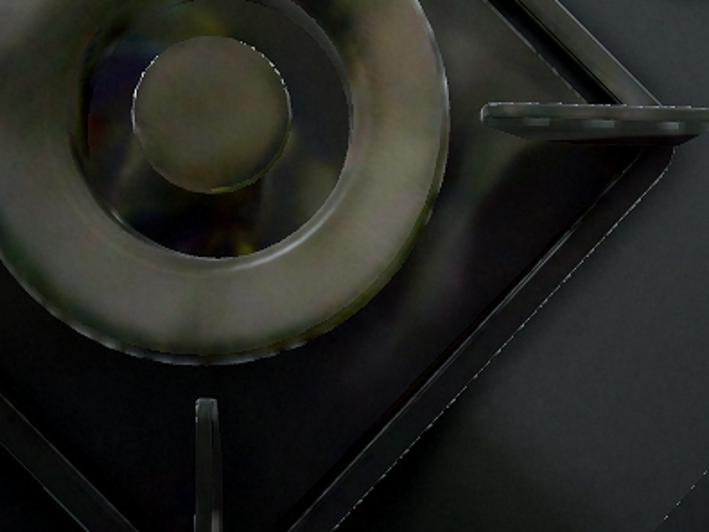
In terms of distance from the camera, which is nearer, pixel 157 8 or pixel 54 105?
pixel 54 105

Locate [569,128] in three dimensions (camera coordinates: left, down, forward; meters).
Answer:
(-0.062, -0.039, 0.321)

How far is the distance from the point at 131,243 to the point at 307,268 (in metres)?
0.047

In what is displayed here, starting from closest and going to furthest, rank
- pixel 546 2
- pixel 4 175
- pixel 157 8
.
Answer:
pixel 4 175 < pixel 157 8 < pixel 546 2

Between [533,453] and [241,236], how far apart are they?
115mm

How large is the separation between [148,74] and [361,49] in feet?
0.190

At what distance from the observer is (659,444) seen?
362 mm

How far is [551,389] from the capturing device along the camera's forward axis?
1.182ft

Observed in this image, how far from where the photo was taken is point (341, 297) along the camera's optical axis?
1.002 ft

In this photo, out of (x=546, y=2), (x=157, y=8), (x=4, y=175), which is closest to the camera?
(x=4, y=175)

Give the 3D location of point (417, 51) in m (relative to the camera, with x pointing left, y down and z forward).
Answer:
(-0.017, -0.059, 0.312)

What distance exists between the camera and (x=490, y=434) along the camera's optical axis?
0.357 meters

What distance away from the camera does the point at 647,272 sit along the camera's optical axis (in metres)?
0.366

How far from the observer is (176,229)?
1.076 feet

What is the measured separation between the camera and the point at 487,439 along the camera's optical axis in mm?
357

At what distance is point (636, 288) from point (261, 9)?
0.148 metres

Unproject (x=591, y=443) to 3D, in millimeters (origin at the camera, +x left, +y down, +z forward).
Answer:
(-75, 56, 360)

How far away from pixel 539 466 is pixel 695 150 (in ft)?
0.381

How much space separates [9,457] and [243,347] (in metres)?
0.090

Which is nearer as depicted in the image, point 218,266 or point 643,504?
point 218,266

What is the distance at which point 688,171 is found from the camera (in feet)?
1.214

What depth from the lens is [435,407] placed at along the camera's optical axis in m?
0.347

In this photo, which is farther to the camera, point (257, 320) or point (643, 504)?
point (643, 504)
